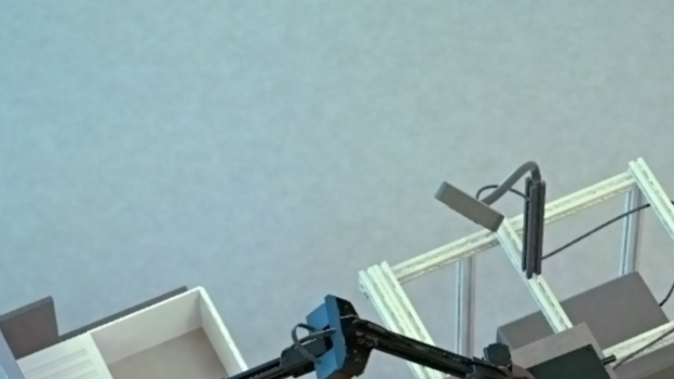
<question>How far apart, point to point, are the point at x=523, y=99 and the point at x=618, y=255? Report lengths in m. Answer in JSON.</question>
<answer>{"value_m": 0.33}</answer>
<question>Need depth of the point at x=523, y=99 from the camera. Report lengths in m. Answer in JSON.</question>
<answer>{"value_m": 5.43}</answer>
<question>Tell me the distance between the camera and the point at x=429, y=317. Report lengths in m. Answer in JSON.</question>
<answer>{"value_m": 5.20}</answer>
